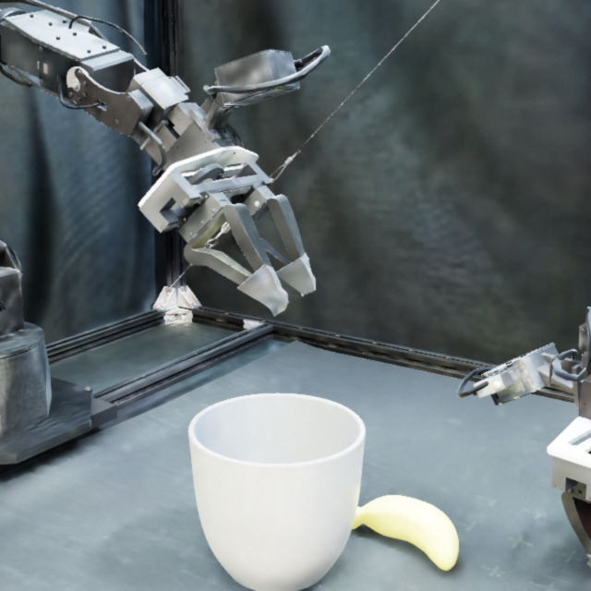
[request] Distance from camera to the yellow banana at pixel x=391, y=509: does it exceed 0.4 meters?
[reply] yes
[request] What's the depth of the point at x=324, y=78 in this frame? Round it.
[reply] 1.07 meters
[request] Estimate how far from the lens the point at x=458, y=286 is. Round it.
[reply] 1.04 meters
